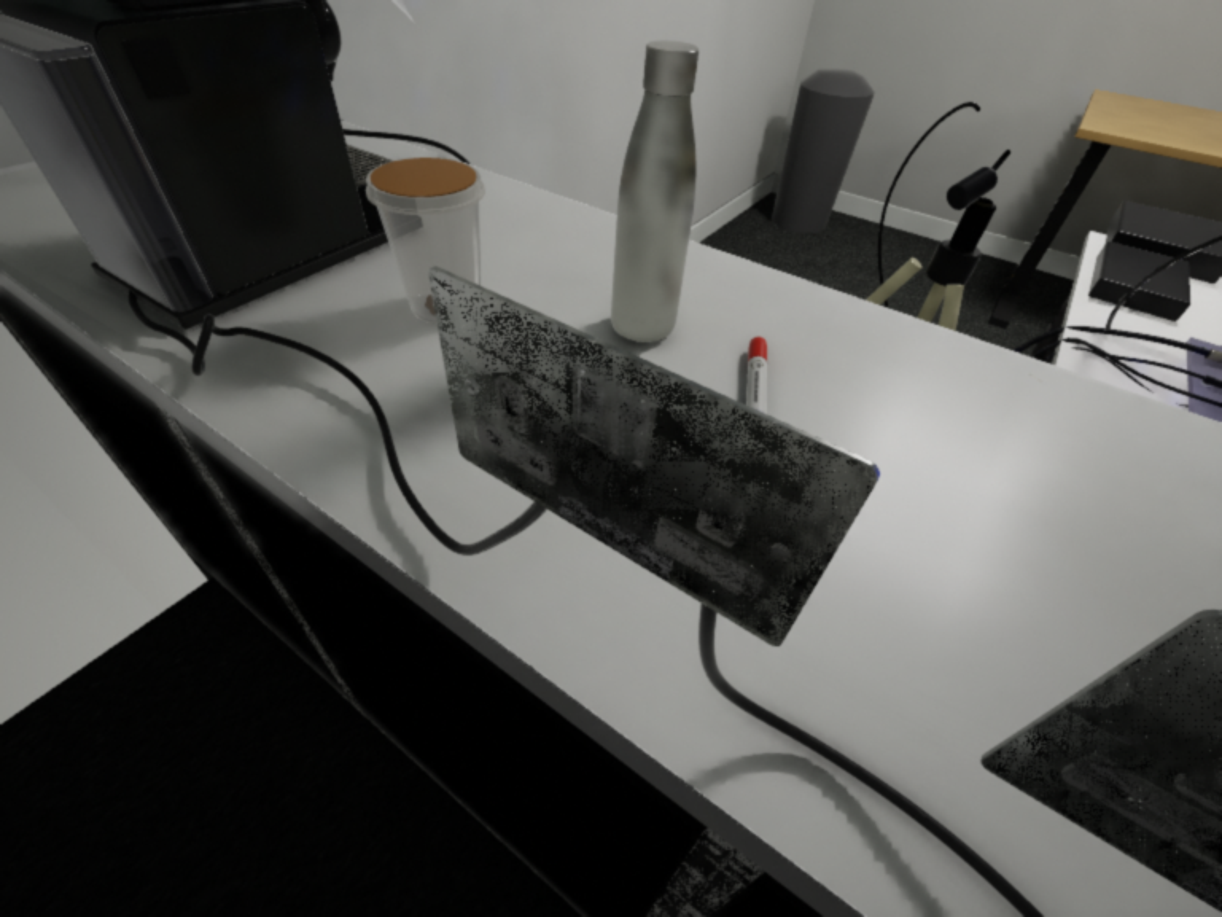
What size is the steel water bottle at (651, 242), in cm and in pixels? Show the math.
Real size ≈ 21.3 cm
Opposite edges: (641, 341), (667, 95)
Size in pixels = √((667 − 641)² + (341 − 95)²) = 247 px
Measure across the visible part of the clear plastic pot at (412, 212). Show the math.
Real size ≈ 8.9 cm
Opposite edges: (391, 251), (478, 217)
Size in pixels = √((478 − 391)² + (251 − 217)²) = 93 px
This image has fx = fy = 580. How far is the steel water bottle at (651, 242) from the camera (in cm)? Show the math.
Distance = focal length × real size / size in pixels = 580 × 21.3 / 247 = 50.0 cm
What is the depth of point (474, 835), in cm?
104.5
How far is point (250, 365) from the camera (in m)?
0.54
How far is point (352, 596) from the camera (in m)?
0.53
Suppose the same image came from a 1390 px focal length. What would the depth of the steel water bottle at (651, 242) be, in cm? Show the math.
Distance = focal length × real size / size in pixels = 1390 × 21.3 / 247 = 119.9 cm
